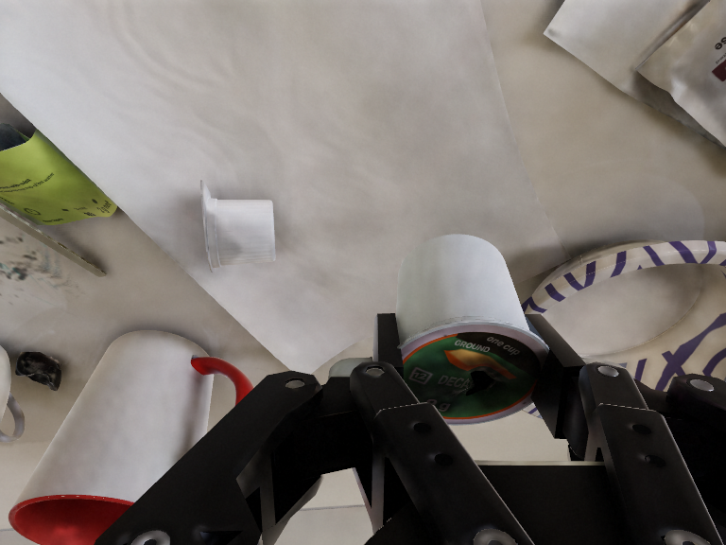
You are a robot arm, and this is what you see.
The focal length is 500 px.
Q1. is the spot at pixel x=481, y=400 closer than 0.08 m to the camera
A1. no

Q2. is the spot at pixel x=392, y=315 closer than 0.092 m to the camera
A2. no

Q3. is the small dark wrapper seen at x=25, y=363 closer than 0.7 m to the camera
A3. yes

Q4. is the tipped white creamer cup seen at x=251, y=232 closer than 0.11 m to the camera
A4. no

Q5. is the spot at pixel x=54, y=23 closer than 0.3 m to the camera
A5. yes

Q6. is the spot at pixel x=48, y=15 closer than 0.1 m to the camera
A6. no

